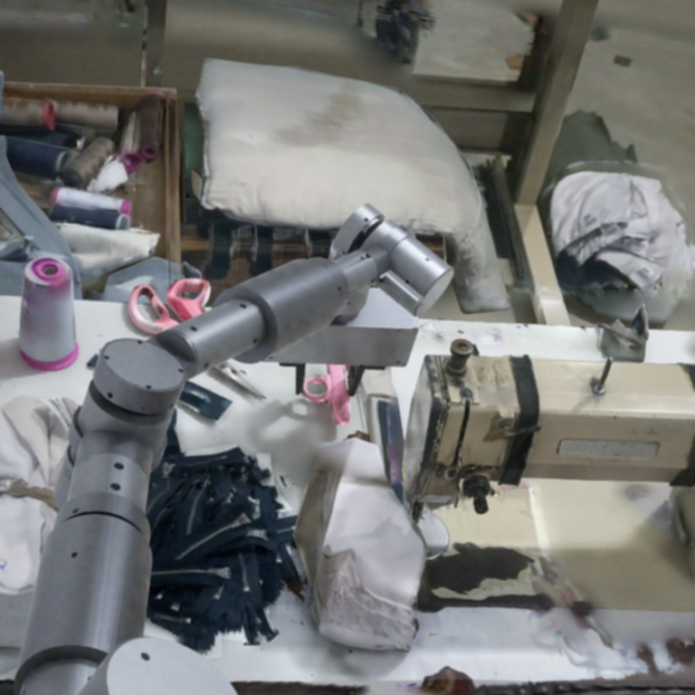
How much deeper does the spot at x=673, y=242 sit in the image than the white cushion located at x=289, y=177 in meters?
About 0.76 m
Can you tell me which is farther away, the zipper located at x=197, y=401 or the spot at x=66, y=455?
The zipper located at x=197, y=401
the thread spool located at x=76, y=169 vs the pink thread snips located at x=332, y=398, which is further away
The thread spool
